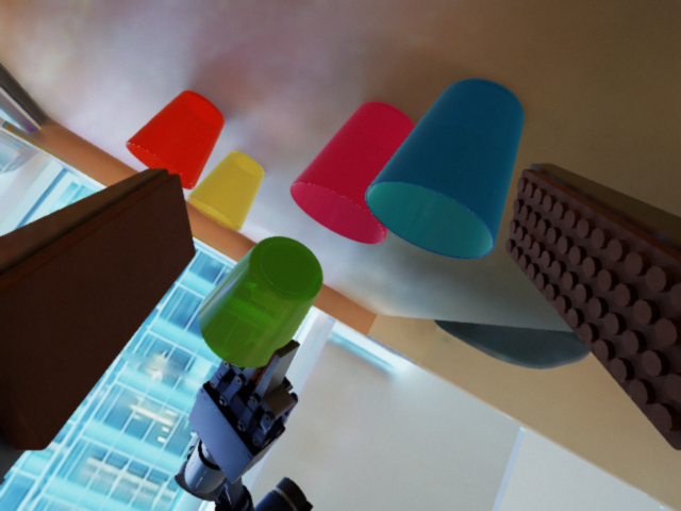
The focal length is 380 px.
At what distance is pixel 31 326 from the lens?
0.04 m

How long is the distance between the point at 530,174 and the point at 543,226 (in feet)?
0.04

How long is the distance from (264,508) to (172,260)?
0.85m

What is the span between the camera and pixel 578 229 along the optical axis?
0.202 feet

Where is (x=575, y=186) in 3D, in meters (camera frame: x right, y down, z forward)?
(0.042, -0.012, 0.068)

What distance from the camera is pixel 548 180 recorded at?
0.07 meters

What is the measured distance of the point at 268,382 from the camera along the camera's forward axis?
30.1 cm

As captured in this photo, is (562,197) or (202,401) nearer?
(562,197)

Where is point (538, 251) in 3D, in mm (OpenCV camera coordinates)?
(38, -1, 74)

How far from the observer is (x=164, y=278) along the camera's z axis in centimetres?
7.7

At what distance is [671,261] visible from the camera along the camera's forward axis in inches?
1.78

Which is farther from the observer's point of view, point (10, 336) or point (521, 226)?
point (521, 226)

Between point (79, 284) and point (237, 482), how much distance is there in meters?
0.64

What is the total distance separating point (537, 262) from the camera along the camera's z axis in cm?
7.7

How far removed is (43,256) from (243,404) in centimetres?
32.2

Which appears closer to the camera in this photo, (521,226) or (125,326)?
(125,326)

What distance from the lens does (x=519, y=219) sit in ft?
0.28
